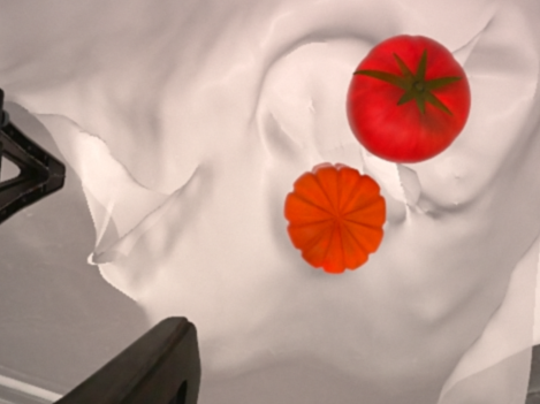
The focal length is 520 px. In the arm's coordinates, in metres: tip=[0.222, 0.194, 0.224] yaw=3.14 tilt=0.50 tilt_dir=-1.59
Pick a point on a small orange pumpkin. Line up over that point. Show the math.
Small orange pumpkin: pixel (333, 208)
Where the gripper would land: (348, 242)
Error right in the picture ≈ -0.009 m
Error up in the picture ≈ 0.021 m
Picture right, in the arm's axes = (cos(yaw), sin(yaw)) = (cos(3.14), sin(3.14)) = (-1.000, 0.002)
Picture up, in the arm's axes = (-sin(yaw), cos(yaw)) = (-0.002, -1.000)
Move = error right × picture right + error up × picture up = -0.009 × (-1.000, 0.002) + 0.021 × (-0.002, -1.000) = (0.009, -0.021) m
Goal = tip + move = (0.222, 0.194) + (0.009, -0.021) = (0.231, 0.173) m
Distance to move = √(0.009² + (-0.021)²) = 0.023 m
Lined up before moving (within 0.02 m)? 0.023 ≥ 0.02, so no
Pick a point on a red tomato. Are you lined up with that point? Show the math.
Red tomato: pixel (418, 74)
Where the gripper would land: (348, 242)
Error right in the picture ≈ 0.041 m
Error up in the picture ≈ 0.099 m
Picture right, in the arm's axes = (cos(yaw), sin(yaw)) = (cos(3.14), sin(3.14)) = (-1.000, 0.002)
Picture up, in the arm's axes = (-sin(yaw), cos(yaw)) = (-0.002, -1.000)
Move = error right × picture right + error up × picture up = 0.041 × (-1.000, 0.002) + 0.099 × (-0.002, -1.000) = (-0.041, -0.099) m
Goal = tip + move = (0.222, 0.194) + (-0.041, -0.099) = (0.181, 0.095) m
Distance to move = √((-0.041)² + (-0.099)²) = 0.107 m
Lined up (within 0.02 m)? 0.107 ≥ 0.02, so no
